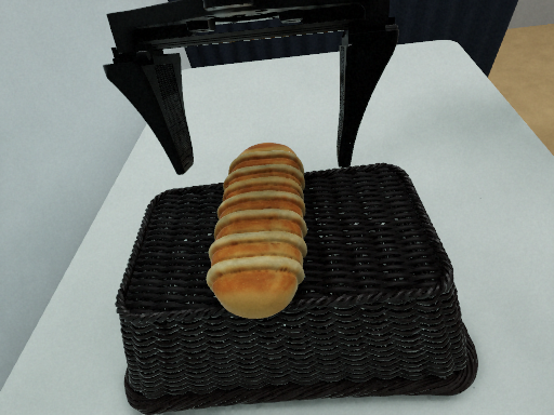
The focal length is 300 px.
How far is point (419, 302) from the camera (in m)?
0.189
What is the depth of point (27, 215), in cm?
33.4
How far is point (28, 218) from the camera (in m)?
0.335
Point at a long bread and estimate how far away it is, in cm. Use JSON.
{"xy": [272, 260], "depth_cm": 17.3}
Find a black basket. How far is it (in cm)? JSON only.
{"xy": [208, 383], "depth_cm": 23.3}
